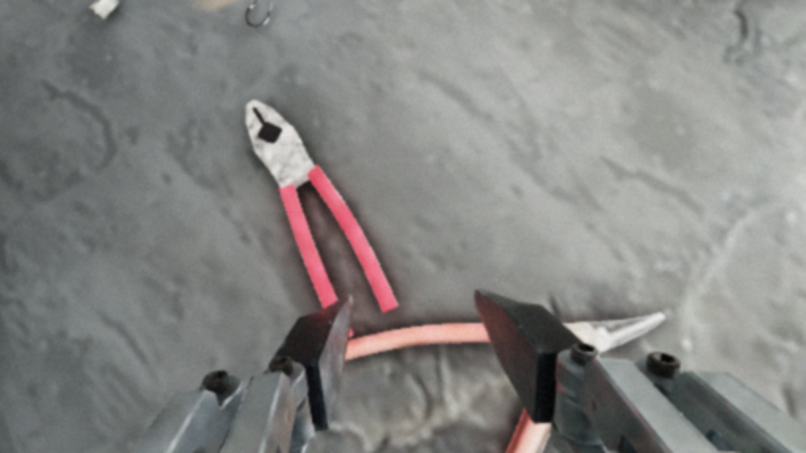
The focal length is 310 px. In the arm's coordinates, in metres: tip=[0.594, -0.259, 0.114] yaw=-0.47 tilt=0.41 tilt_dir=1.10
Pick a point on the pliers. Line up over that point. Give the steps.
Pliers: pixel (273, 130)
Going straight down, the gripper lands at: (408, 298)
Gap right in the image: about -0.082 m
Gap up in the image: about 0.113 m
Image right, in the arm's axes = (cos(yaw), sin(yaw)) = (cos(-0.47), sin(-0.47)) = (0.892, -0.453)
Image up, in the arm's axes = (-sin(yaw), cos(yaw)) = (0.453, 0.892)
Move = gap right * image right + gap up * image up = -0.082 * (0.892, -0.453) + 0.113 * (0.453, 0.892) = (-0.022, 0.138) m
Goal = tip + move = (0.594, -0.259) + (-0.022, 0.138) = (0.572, -0.121) m
Length of the move = sqrt((-0.022)^2 + 0.138^2) = 0.140 m
Lined up before moving (within 0.02 m)? 0.140 >= 0.02, so no
